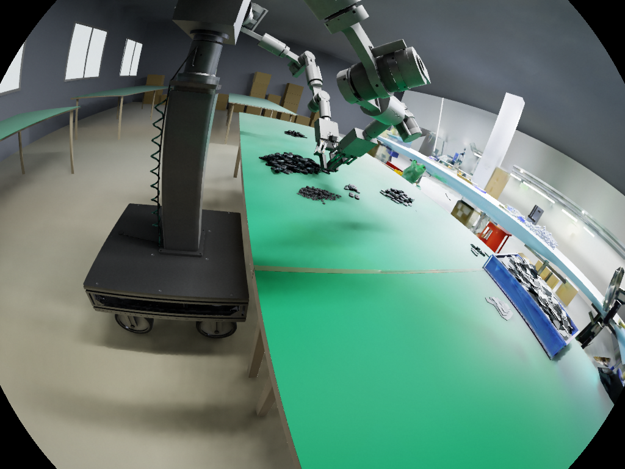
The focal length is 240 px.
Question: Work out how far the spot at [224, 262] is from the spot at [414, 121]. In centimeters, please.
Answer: 79.7 cm

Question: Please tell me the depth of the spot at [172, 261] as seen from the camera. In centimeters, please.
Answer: 77.3 cm

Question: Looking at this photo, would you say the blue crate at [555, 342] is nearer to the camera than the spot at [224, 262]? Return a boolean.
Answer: true

